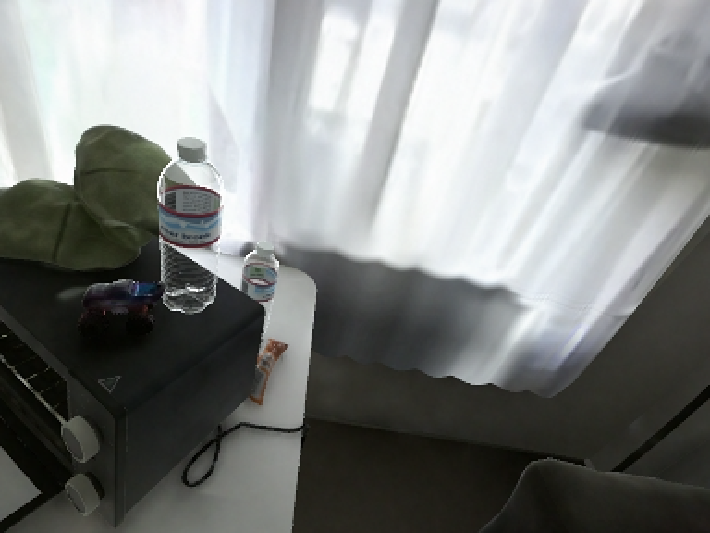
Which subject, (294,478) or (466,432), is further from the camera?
(466,432)

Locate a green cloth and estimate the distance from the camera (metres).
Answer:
(36,221), 0.395 metres

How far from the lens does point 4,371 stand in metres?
0.449

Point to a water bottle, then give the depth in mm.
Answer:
[202, 182], 328 mm

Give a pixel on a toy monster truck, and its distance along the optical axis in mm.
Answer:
[89,326], 341 mm

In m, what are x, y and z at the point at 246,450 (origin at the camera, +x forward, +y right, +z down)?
(0.500, -0.156, 0.261)

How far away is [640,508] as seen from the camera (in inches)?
29.06

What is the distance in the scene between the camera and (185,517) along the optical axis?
0.415 m

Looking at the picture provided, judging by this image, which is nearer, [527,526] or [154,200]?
[154,200]

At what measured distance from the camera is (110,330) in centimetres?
36.0

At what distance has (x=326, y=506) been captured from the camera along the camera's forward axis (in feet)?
3.807

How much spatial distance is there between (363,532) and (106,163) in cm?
123.9

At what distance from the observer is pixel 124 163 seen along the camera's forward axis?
16.60 inches

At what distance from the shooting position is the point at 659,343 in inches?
48.74

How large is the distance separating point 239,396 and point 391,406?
98.2cm

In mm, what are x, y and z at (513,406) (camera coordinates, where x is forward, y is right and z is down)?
(1400, 573, 517)

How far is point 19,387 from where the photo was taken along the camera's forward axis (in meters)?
0.439

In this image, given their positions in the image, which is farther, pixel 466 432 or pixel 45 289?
pixel 466 432

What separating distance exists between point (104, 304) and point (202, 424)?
20.2 centimetres

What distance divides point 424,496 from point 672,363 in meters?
0.930
